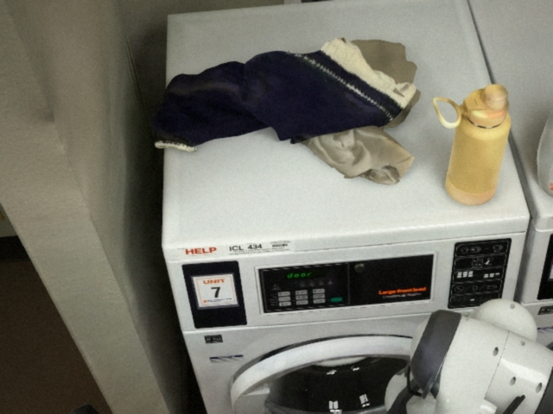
From the viewpoint of this shot, is the black control panel at pixel (394, 285) under 3m away? Yes or no?
Yes
Estimate the distance that separates the yellow water bottle at pixel (473, 181) and the navy blue cloth at pixel (246, 99).
0.45m
I want to know how far the grey beige cloth at pixel (375, 155) is from the black control panel at pixel (394, 285).
0.26m
